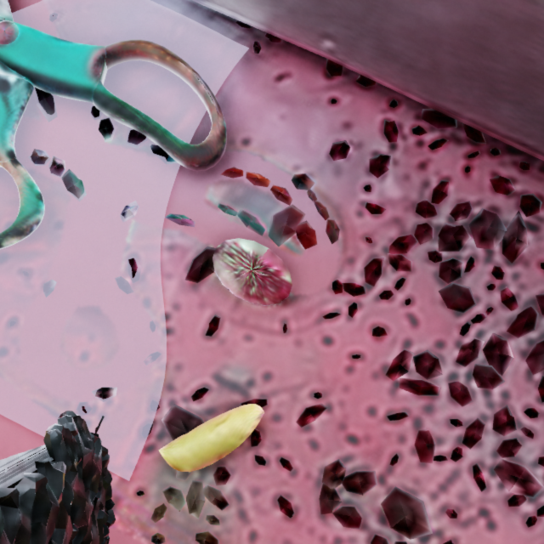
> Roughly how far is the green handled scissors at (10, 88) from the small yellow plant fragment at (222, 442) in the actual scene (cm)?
12.4 cm
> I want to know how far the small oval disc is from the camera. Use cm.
24.8 cm
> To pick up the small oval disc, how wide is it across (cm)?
1.7 cm
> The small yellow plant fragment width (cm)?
1.1 cm
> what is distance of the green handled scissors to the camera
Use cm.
26.2 cm
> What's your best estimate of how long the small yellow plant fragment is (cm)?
2.9 cm
